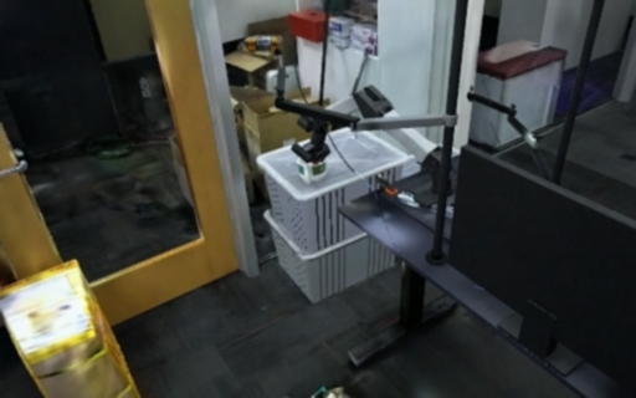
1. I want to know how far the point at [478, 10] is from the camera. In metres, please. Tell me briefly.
Close to 2.60 metres.
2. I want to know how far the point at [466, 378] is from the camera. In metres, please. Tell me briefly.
Close to 1.96 metres.
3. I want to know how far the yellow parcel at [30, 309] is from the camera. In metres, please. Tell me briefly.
Close to 1.75 metres.
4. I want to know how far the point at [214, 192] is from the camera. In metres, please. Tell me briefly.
Close to 2.29 metres.
